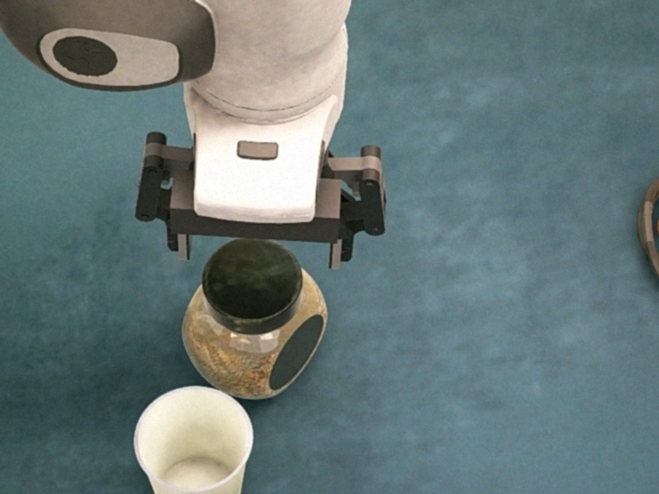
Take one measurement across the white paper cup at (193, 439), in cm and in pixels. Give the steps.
Actual size ≈ 7.4 cm
Edges: (133, 439), (253, 439)
Size in the image = 253 - 133 = 120 px
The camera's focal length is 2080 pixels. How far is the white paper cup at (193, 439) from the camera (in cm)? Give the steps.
Depth = focal length × actual size / size in the image = 2080 × 7.4 / 120 = 128.3 cm
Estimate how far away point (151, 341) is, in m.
1.422
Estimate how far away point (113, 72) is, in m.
1.041
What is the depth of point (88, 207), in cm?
148.1
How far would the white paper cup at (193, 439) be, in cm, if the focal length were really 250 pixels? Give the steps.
Depth = focal length × actual size / size in the image = 250 × 7.4 / 120 = 15.4 cm
